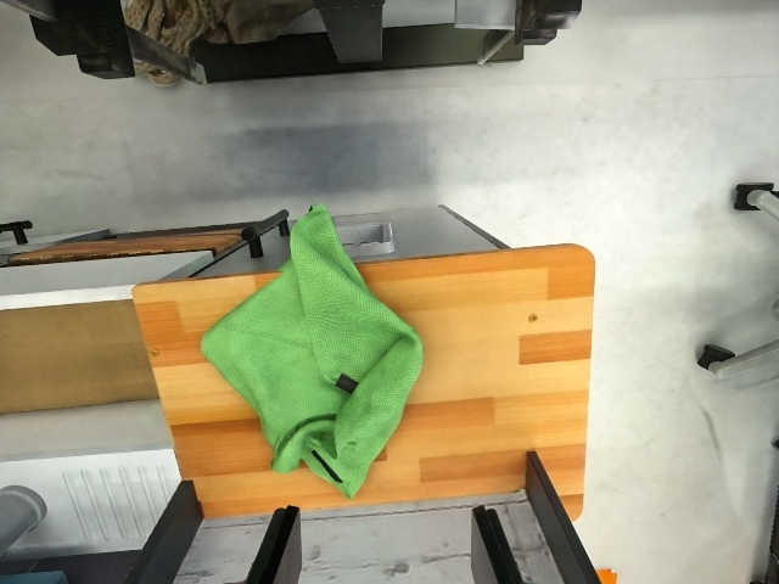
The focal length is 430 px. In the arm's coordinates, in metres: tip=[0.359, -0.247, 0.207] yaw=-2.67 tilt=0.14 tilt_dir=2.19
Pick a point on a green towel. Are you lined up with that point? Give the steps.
Green towel: at (269, 348)
Going straight down, the gripper lands at: (382, 307)
Offset right in the picture ≈ -0.099 m
Offset up in the picture ≈ -0.046 m
Picture right, in the arm's axes = (cos(yaw), sin(yaw)) = (cos(-2.67), sin(-2.67)) = (-0.891, -0.454)
Picture up, in the arm's axes = (-sin(yaw), cos(yaw)) = (0.454, -0.891)
Move = offset right × picture right + offset up × picture up = -0.099 × (-0.891, -0.454) + (-0.046) × (0.454, -0.891) = (0.067, 0.086) m
Goal = tip + move = (0.359, -0.247) + (0.067, 0.086) = (0.426, -0.161) m
Distance to move = √(0.067² + 0.086²) = 0.109 m
Lined up (within 0.02 m)? 0.109 ≥ 0.02, so no
